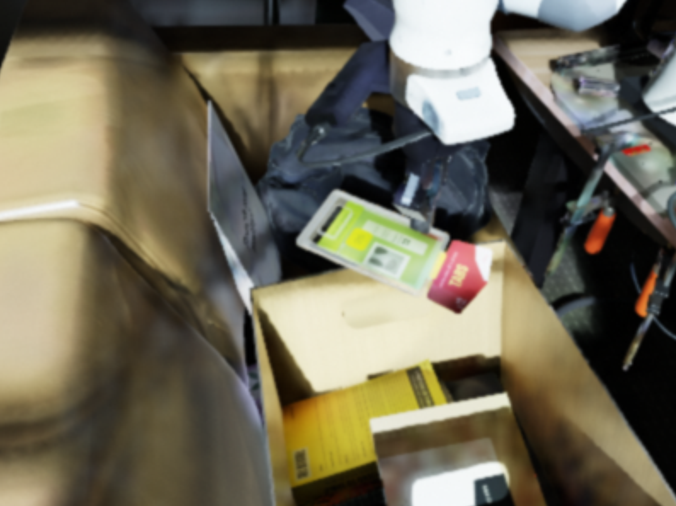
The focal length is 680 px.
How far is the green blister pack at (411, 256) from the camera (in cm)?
70.9
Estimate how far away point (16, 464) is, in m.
0.419
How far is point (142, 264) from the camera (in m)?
0.688
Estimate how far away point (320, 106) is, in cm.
60.1
